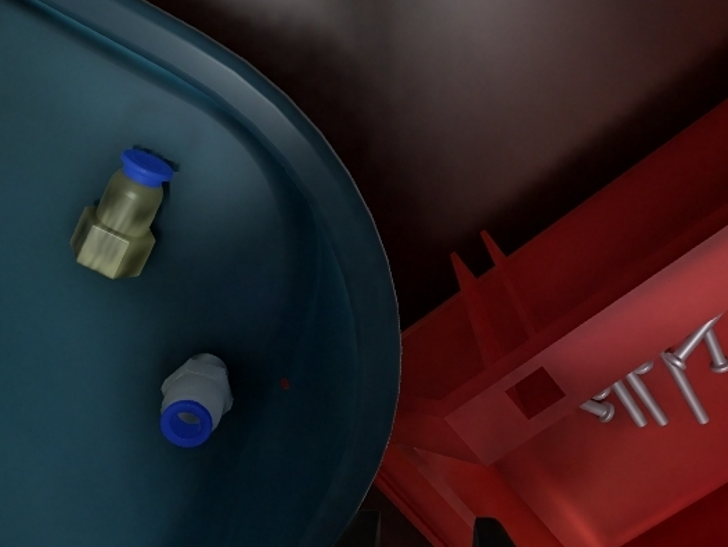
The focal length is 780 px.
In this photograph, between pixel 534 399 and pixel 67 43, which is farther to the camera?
pixel 67 43

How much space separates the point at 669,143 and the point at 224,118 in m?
0.091

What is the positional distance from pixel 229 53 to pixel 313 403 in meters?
0.069

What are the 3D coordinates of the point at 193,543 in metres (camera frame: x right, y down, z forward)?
(-0.042, 0.066, 0.190)

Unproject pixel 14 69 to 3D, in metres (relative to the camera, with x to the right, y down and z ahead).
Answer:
(-0.070, -0.041, 0.156)

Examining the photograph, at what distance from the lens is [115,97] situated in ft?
0.518

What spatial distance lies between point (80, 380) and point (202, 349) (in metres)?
0.030

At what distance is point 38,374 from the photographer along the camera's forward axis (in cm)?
18.0

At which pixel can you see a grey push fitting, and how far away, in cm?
[199,395], 16.1 cm

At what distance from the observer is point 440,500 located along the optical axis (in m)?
0.163

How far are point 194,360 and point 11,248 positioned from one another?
47 millimetres

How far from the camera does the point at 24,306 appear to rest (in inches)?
6.84

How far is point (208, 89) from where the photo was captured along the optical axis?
0.094 m

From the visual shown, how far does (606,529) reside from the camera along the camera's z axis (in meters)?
0.198

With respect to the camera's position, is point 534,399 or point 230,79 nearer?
point 230,79

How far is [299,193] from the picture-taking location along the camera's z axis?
0.163m

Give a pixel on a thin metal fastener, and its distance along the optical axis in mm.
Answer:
[642, 391], 180 mm

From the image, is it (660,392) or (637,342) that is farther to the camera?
(660,392)

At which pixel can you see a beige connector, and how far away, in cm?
[103,240], 15.4 cm

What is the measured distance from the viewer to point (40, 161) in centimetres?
16.2
